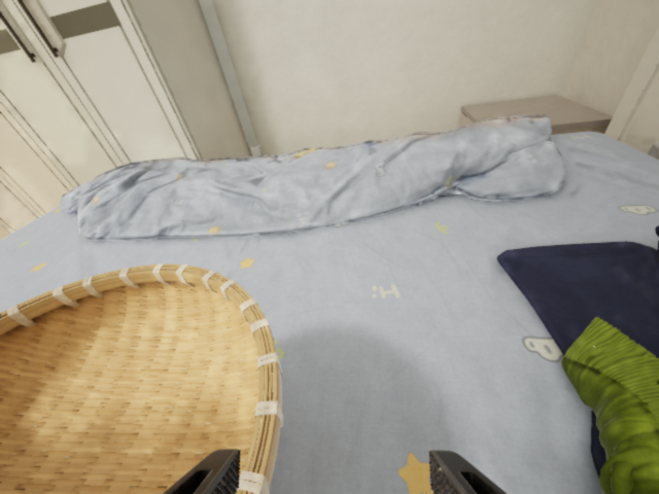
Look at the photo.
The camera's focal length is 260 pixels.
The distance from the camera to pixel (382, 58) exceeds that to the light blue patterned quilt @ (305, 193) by 553 mm.
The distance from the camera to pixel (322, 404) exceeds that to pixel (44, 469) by 142 mm.
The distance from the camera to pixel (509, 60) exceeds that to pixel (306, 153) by 286 mm.
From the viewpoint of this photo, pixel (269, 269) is 548 mm away.
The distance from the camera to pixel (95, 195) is 894 mm.
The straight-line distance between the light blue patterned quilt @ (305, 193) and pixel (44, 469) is 594 mm.
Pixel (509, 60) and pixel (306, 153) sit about 1079 mm from each other.
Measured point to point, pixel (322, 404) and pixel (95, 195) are 1054 mm apart.
